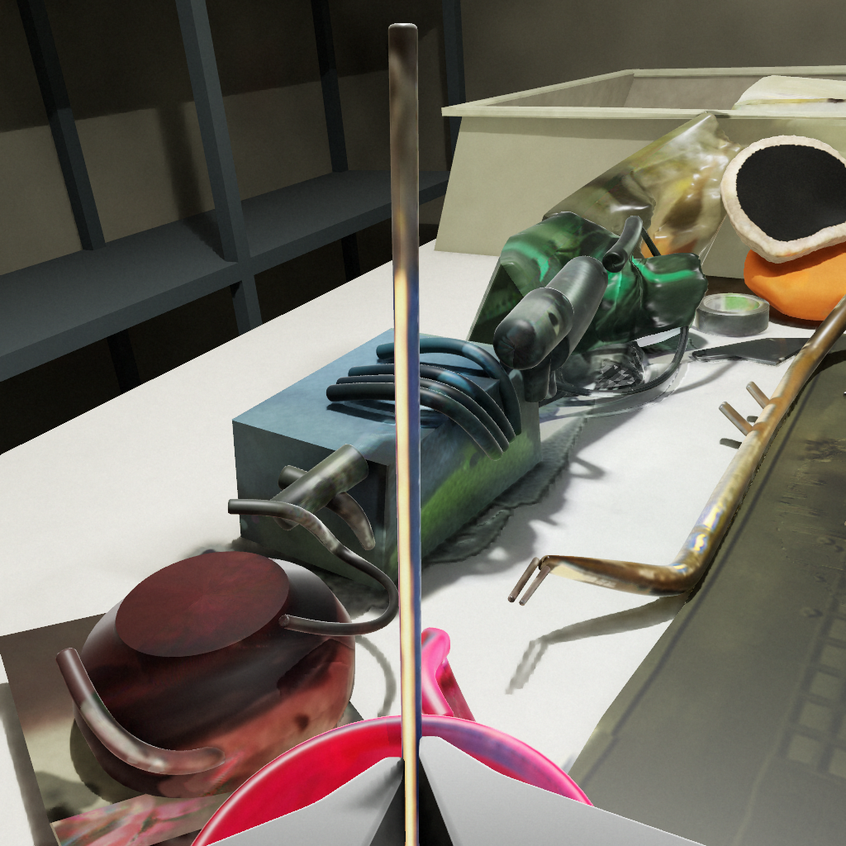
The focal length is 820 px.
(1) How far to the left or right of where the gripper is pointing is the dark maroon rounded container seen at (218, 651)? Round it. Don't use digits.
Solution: left seven centimetres
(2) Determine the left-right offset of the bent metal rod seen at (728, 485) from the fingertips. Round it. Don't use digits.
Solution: right seventeen centimetres
